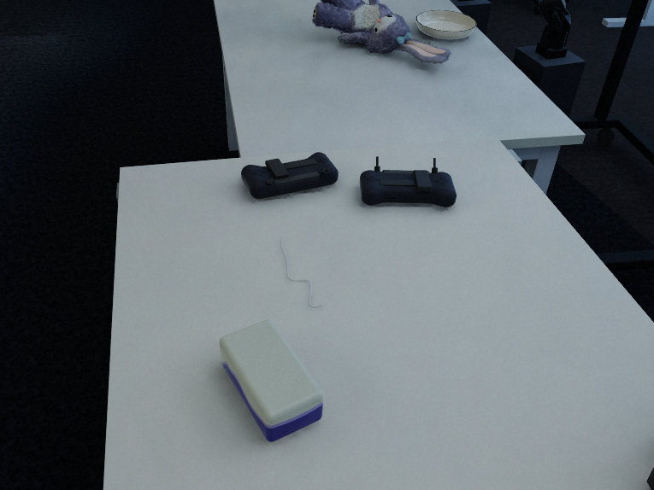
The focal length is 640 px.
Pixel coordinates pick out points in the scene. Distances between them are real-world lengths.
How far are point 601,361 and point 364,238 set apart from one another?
420 millimetres

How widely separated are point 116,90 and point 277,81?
1.865 m

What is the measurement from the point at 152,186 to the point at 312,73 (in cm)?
62.8

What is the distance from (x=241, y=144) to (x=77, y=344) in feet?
3.018

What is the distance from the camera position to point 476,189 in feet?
4.056

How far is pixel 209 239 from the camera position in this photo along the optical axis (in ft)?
3.557

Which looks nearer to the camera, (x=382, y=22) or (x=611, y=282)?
(x=611, y=282)

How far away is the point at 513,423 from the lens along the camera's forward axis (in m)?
0.816

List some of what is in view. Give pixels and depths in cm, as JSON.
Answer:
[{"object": "purple rabbit doll", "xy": [346, 20], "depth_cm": 175.7}, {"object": "dark controller", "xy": [278, 175], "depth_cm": 116.9}, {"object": "white dish", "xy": [459, 29], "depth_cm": 191.7}]

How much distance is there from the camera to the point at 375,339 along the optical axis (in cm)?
92.1

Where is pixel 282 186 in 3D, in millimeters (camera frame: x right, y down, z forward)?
(-82, -108, 1172)

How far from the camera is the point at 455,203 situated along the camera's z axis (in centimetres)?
119.5

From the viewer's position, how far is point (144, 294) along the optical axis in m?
0.975

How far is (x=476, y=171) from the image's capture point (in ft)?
4.223

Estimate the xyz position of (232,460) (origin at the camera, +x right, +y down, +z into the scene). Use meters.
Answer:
(-0.113, 0.258, 0.760)

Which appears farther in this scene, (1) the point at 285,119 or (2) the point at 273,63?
(2) the point at 273,63

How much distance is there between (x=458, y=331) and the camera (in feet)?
3.080

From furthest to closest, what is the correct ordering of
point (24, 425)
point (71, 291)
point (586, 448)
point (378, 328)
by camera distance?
point (71, 291) → point (24, 425) → point (378, 328) → point (586, 448)
